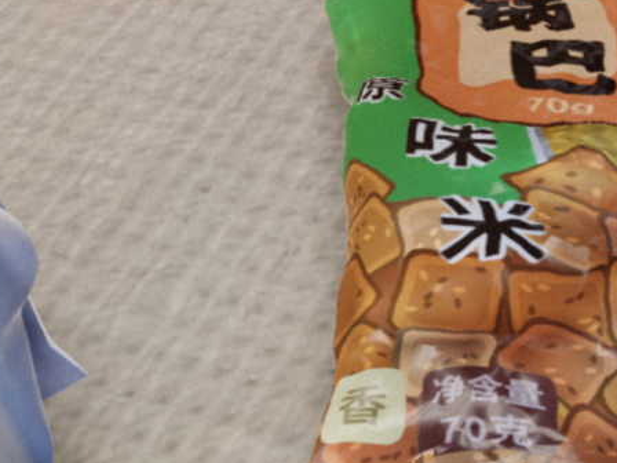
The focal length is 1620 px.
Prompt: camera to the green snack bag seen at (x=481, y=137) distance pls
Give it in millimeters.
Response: 360 millimeters

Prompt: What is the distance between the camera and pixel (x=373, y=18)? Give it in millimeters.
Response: 405 millimeters

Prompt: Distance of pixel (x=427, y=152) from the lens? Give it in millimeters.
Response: 355 millimeters

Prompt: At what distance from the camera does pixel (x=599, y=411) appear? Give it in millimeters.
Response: 309 millimeters

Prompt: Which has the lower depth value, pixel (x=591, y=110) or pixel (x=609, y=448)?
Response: Pixel (x=609, y=448)

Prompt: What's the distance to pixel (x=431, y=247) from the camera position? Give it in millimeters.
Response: 334 millimeters

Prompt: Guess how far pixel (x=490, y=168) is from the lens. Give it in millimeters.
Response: 349 millimeters

